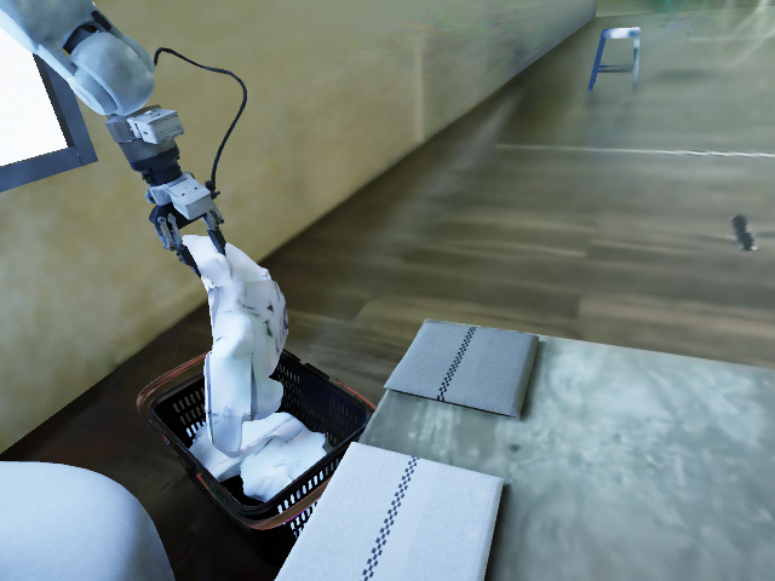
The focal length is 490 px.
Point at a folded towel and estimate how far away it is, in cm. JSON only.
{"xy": [434, 369], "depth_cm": 55.6}
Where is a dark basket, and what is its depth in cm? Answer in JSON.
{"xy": [253, 517], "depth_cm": 68.8}
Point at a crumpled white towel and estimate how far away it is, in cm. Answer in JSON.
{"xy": [263, 332], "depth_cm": 83.9}
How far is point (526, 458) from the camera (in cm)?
46.0
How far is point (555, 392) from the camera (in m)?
0.53
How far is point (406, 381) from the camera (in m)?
0.54
